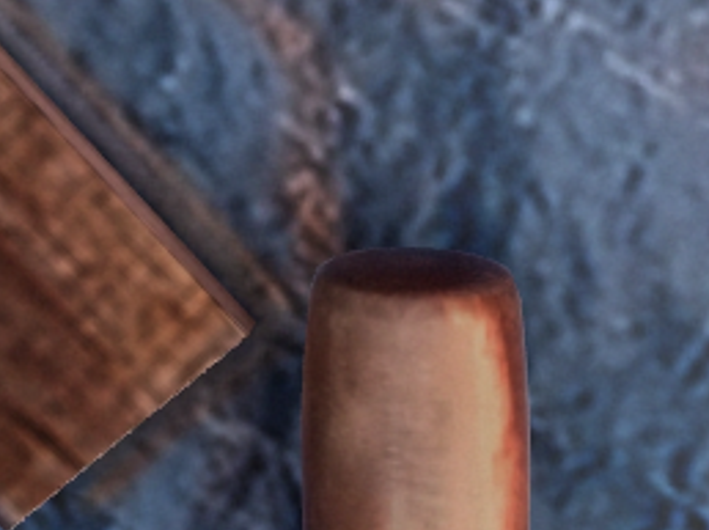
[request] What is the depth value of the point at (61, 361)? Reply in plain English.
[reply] Looks like 17.7 cm.
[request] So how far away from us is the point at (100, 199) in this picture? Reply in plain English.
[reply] Its depth is about 17.3 cm.
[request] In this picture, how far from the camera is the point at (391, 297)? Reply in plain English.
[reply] 15.9 cm, roughly.
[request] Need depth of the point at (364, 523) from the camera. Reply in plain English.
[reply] Its depth is about 16.4 cm.
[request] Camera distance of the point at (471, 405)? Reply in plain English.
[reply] I'd say 16.1 cm.
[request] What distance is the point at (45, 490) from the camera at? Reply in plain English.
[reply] Somewhere near 17.9 cm.
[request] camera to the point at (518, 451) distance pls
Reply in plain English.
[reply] Depth: 16.7 cm.
